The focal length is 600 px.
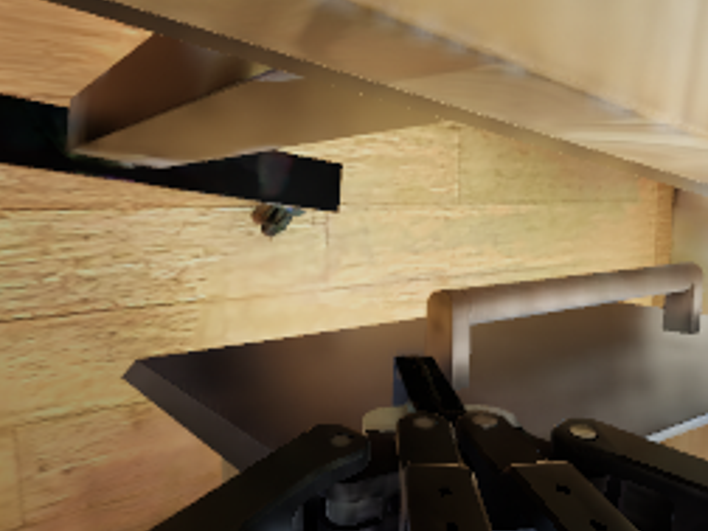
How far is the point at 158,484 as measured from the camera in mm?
848

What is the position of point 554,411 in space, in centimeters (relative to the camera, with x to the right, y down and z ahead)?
(7.0, 5.3, 21.7)

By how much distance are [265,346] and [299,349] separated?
0.057ft

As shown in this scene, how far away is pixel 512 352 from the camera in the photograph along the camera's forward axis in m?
0.292

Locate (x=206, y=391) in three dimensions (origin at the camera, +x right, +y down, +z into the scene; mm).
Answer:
(-59, 50, 228)

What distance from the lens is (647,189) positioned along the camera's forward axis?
5.005ft

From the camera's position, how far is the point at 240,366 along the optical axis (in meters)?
0.260

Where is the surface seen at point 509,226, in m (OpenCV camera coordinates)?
(0.304, -0.075, 1.248)

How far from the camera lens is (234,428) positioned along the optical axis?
0.196m

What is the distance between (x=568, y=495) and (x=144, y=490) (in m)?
0.866

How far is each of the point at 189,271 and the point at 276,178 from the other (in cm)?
19.3

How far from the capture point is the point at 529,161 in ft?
4.157

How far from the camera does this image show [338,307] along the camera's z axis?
1014 millimetres

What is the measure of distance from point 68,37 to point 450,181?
0.678 m

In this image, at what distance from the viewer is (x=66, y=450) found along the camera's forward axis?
30.30 inches

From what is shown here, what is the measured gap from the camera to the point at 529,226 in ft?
4.210

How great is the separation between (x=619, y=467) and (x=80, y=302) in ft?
2.544
